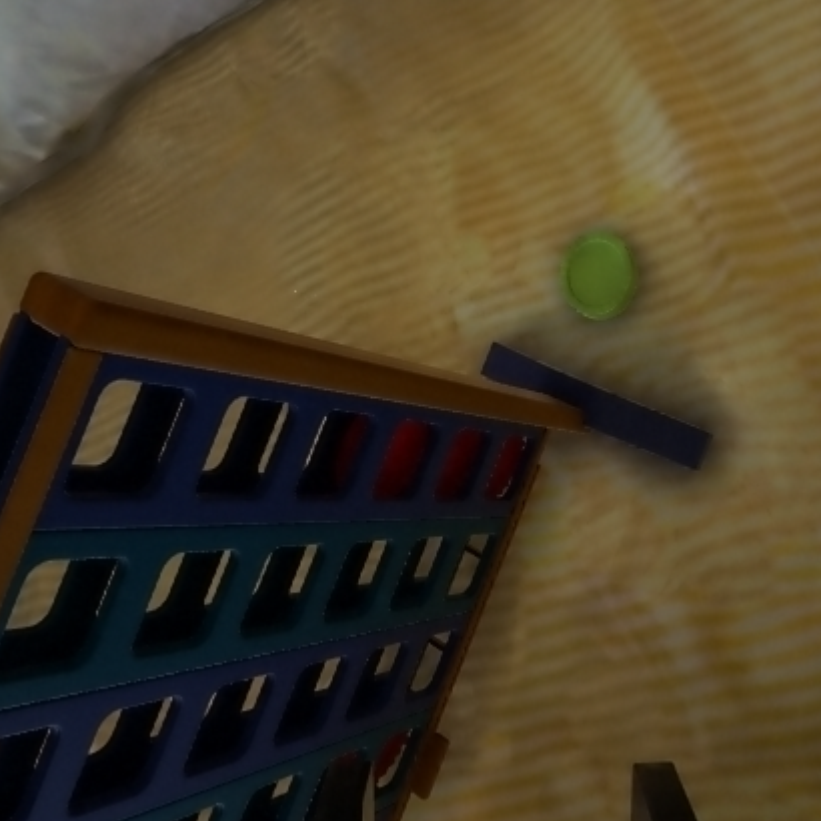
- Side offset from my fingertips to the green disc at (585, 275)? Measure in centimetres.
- Right 4.1 cm.
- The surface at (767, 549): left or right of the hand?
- Right.
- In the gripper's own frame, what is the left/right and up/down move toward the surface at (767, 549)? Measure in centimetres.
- Right 10.0 cm, then down 1.0 cm.
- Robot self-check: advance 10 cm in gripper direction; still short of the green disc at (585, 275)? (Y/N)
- Y.
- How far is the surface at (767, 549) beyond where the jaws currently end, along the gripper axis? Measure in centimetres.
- 16.6 cm.
